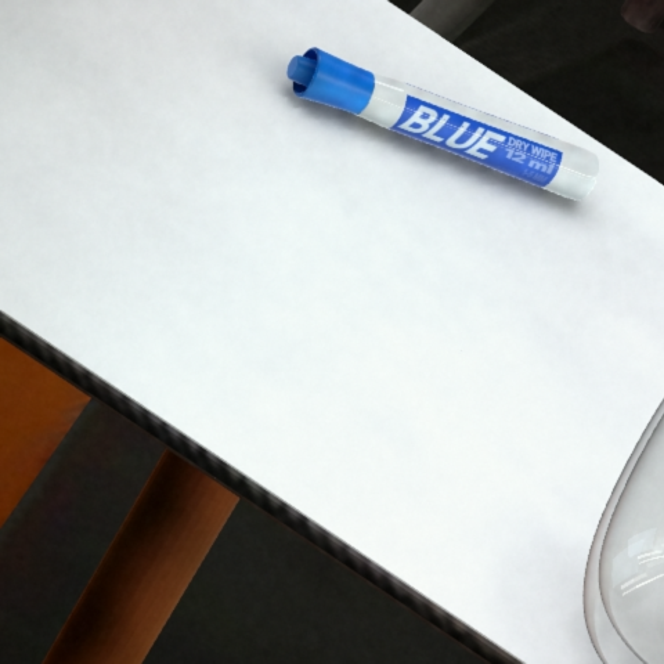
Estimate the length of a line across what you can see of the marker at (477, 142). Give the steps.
Actual size ~ 1.7 cm
Endpoints: (471, 160), (489, 113)
Apparent size = sqrt((489 - 471)**2 + (160 - 113)**2) = 50 px
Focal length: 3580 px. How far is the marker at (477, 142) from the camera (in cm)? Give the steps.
Depth = focal length * actual size / apparent size = 3580 * 1.7 / 50 = 121.7 cm
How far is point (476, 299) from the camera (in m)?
1.174
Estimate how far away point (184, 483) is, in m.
1.376
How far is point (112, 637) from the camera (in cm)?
141.5
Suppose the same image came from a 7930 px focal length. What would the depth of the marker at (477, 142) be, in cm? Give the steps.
Depth = focal length * actual size / apparent size = 7930 * 1.7 / 50 = 269.6 cm
